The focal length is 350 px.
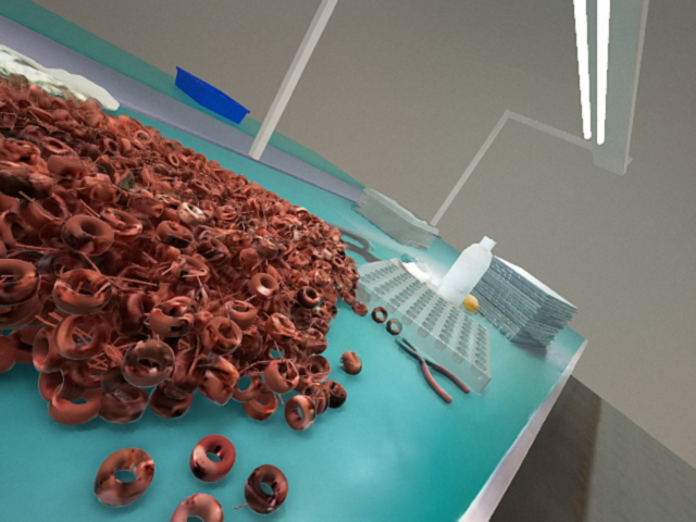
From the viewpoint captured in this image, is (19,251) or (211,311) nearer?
(19,251)

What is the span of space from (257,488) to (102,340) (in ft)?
0.416

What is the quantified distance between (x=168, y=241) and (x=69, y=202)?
2.58 inches

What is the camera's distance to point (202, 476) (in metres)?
0.208

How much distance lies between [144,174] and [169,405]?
39.3 cm

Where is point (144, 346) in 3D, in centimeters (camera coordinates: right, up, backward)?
(-11.8, -5.0, -20.5)

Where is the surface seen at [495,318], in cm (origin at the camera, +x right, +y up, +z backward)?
(42.2, -16.3, -100.9)

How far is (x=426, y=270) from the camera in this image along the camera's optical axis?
86.9 centimetres

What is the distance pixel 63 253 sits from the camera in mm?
220

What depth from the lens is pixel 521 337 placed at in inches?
37.91

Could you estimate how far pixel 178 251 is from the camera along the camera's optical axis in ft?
0.919

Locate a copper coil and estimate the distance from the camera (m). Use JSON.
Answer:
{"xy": [166, 396], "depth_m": 0.228}

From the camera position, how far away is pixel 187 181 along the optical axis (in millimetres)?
602

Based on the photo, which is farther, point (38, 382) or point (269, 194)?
point (269, 194)

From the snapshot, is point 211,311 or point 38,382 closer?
point 38,382

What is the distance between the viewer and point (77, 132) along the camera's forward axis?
1.622ft

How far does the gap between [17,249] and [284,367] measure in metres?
0.186

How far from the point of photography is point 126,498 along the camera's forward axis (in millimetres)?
177
